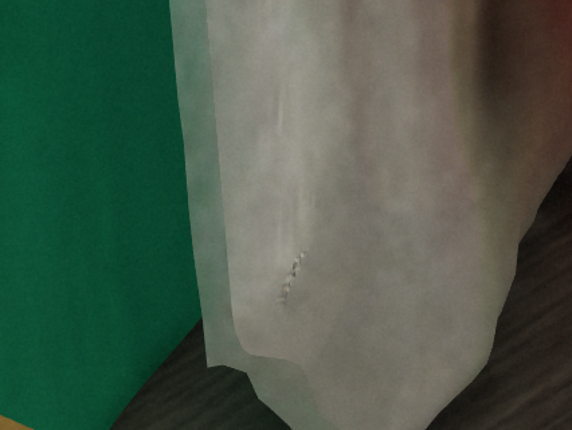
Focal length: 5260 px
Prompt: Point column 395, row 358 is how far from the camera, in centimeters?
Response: It's 59.0 centimetres away.

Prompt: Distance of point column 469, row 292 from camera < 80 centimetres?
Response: Yes.

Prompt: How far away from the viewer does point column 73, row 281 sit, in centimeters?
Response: Close to 62.0 centimetres.

